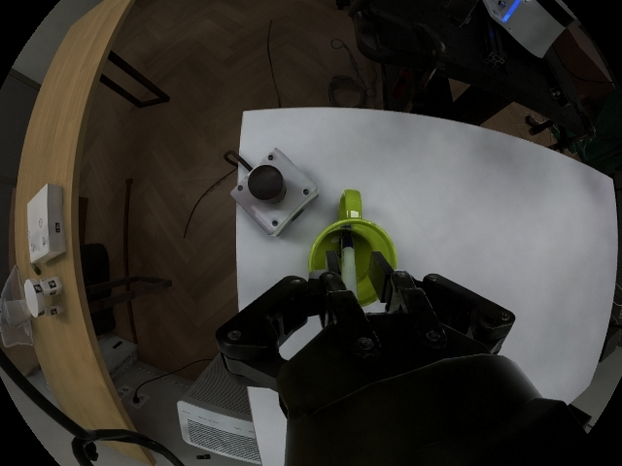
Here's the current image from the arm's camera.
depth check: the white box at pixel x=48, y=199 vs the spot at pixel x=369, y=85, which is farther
The spot at pixel x=369, y=85.
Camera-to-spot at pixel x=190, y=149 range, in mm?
1054 mm.
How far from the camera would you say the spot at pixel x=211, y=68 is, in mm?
1066 mm.
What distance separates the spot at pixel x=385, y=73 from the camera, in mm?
959 mm.
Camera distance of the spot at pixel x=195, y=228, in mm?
1043 mm.
